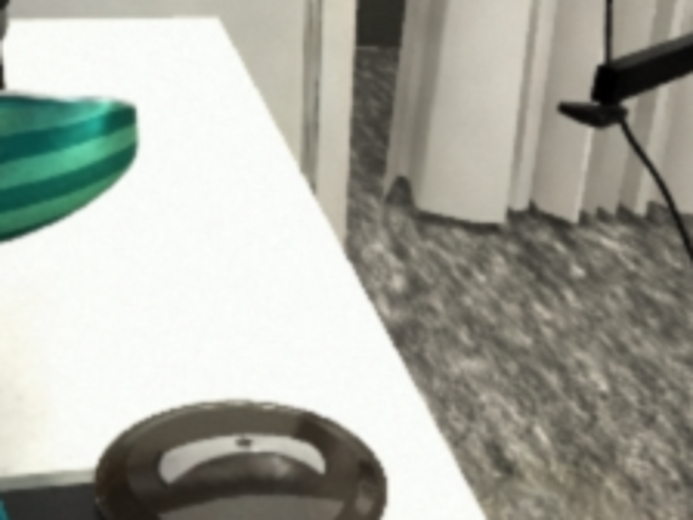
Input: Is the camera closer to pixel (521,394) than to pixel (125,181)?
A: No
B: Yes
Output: A
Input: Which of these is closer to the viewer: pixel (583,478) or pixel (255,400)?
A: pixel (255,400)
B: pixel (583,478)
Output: A
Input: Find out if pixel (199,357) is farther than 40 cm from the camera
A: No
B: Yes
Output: B
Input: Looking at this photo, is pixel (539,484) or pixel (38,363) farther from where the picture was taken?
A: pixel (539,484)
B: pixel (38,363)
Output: A
